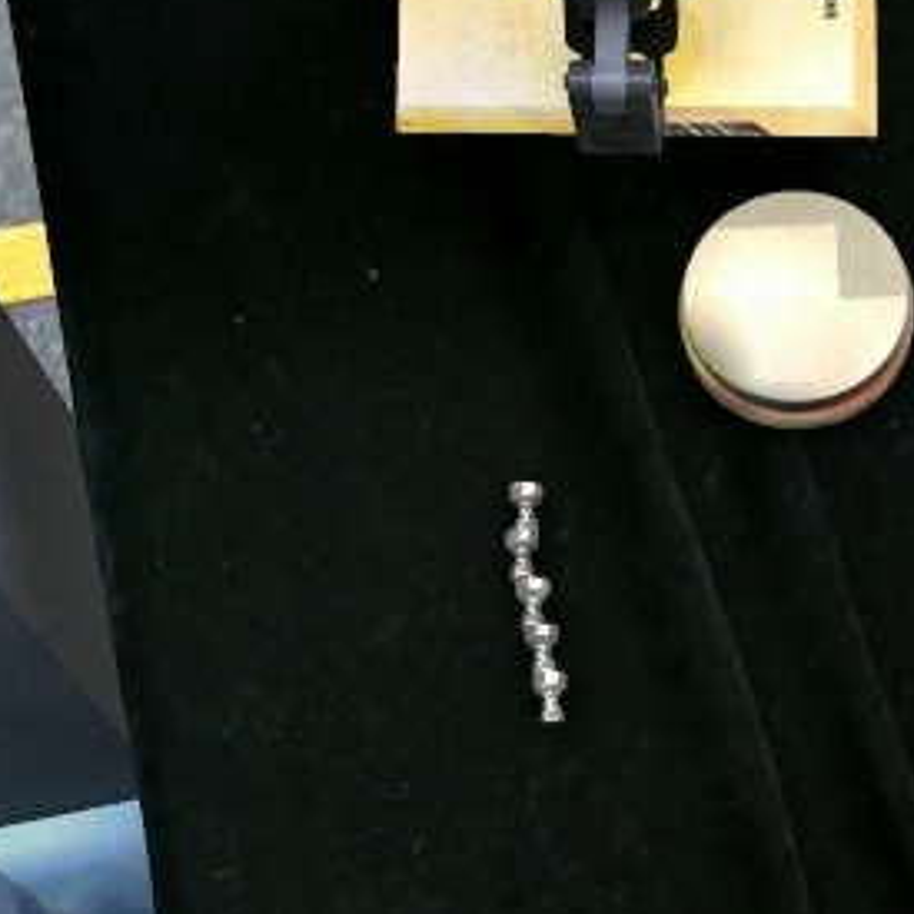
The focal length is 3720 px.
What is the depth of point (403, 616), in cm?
120.3
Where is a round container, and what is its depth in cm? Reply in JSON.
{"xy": [759, 413], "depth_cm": 119.7}
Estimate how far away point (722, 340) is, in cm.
119.4
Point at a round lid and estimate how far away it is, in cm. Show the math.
Position in the image: (766, 297)
Opposite edges: (681, 302), (906, 302)
Size in the image = 906 - 681 = 225 px
Physical size ≈ 7.2 cm
Distance from the camera = focal length × physical size / size in the image = 3720 × 7.2 / 225 = 119.0 cm
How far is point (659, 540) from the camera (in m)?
1.20
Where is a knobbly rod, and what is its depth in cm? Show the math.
Position in the image: (543, 636)
Opposite edges: (519, 482), (549, 727)
Size in the image = √((549 - 519)² + (727 - 482)²) = 247 px
Physical size ≈ 8.1 cm
Distance from the camera = focal length × physical size / size in the image = 3720 × 8.1 / 247 = 122.0 cm
